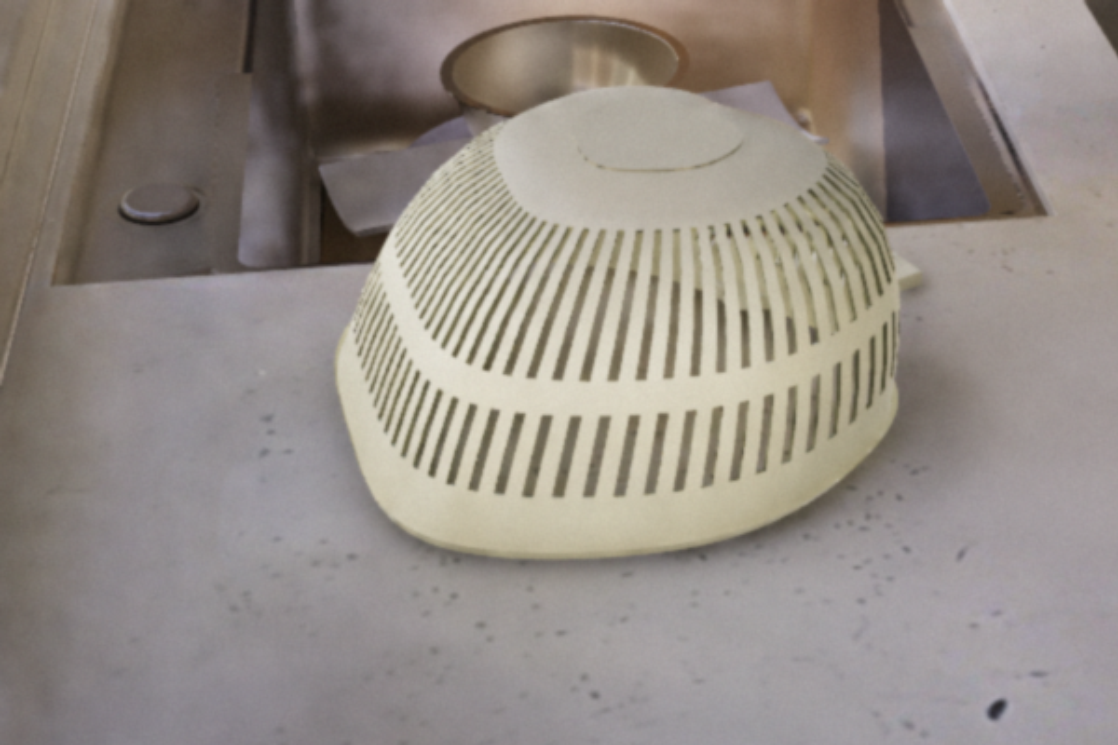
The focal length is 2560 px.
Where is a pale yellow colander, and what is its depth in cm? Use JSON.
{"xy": [563, 176], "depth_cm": 96.5}
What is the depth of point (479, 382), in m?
0.936
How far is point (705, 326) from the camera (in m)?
0.931
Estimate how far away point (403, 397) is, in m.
0.960
